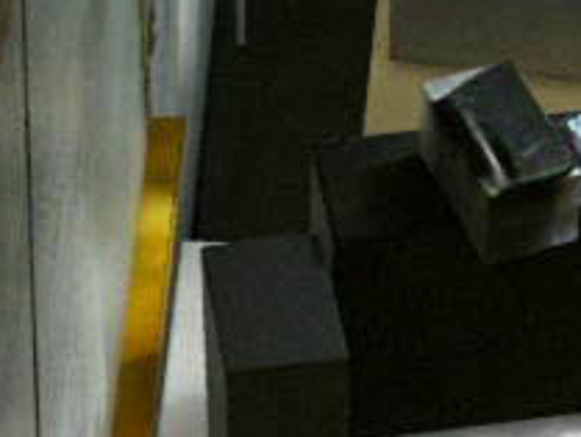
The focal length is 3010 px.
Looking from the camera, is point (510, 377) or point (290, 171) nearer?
point (510, 377)

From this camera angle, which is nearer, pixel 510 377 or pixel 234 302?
pixel 234 302

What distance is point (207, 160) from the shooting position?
565.1 centimetres

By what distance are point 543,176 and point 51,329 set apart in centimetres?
83.5

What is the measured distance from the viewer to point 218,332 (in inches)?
152.85

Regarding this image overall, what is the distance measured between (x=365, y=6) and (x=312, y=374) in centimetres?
218.3

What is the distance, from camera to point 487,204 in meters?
3.84

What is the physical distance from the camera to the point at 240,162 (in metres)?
5.64

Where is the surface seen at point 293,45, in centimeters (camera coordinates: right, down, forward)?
(0.5, -33.6, 587.2)

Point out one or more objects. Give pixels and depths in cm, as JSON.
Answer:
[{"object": "box", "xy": [521, 210], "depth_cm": 386.1}]

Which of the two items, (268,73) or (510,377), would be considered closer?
(510,377)

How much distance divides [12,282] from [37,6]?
303mm

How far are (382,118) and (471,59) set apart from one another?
0.555ft

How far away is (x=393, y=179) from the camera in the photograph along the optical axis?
13.205 ft

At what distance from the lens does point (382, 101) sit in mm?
4470

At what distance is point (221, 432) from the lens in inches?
158.12

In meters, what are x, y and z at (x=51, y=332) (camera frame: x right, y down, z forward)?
(-0.261, 0.124, 3.281)

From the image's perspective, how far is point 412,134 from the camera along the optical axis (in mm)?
4084
